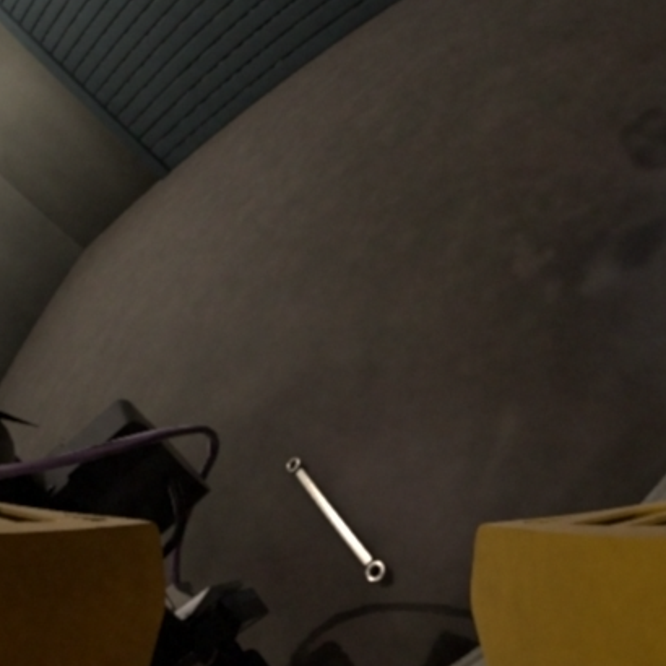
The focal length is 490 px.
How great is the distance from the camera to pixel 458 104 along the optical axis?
0.673m

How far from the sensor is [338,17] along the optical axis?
60.76 inches

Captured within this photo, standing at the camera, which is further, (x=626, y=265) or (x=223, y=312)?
(x=223, y=312)

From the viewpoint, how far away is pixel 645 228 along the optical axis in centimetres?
33.7

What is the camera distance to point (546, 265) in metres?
0.394

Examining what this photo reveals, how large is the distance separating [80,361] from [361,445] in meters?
1.097

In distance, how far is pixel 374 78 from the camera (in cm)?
102.6

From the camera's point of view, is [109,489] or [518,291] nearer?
[109,489]

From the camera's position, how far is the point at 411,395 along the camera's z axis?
0.417m

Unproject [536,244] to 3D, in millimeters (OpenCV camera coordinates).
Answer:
(188, -78, 415)

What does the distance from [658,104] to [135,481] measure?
1.847 feet

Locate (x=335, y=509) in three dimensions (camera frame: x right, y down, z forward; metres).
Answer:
(0.002, 0.150, 0.395)

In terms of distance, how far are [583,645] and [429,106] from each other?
2.708 feet

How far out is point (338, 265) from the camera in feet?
2.053

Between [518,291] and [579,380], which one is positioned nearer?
[579,380]

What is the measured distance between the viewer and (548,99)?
525mm

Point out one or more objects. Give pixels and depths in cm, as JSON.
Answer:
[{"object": "silver metal wrench", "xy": [350, 541], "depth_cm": 35.8}]

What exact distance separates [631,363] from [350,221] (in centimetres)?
46.3
